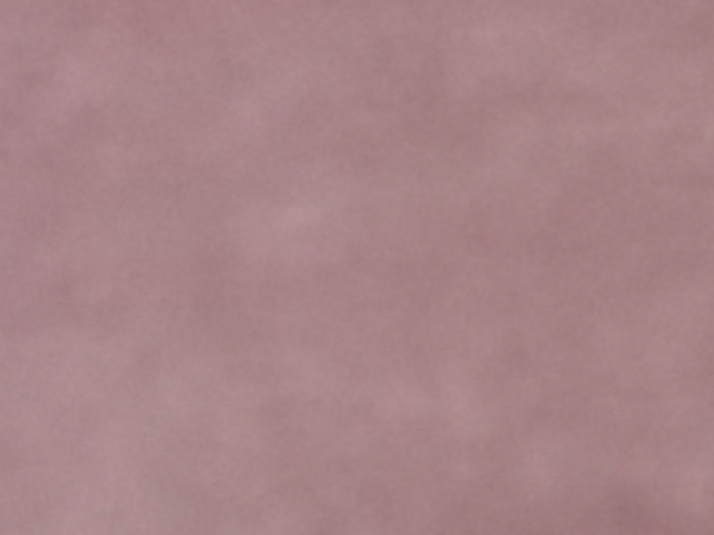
What's the z-distance of the spot at [140, 279] from the camera? [centimeters] 53.6 centimetres
Any idea how far the spot at [140, 279] is from the spot at [306, 191]? [centimeters] 3.9 centimetres
Taking 23 centimetres as the threshold, is the spot at [306, 191] beyond it from the camera? yes
Checking: how far is the spot at [447, 357] from my camera right now? [centimeters] 51.2 centimetres
Check whether the distance from the camera to the spot at [70, 472] is below 25 centimetres. no
I'd like the distance from the camera to the spot at [712, 124]. [centimeters] 54.7 centimetres
Compute the norm of the vector from the spot at [445, 426] to the spot at [405, 514]. [centimeters] 2.1 centimetres
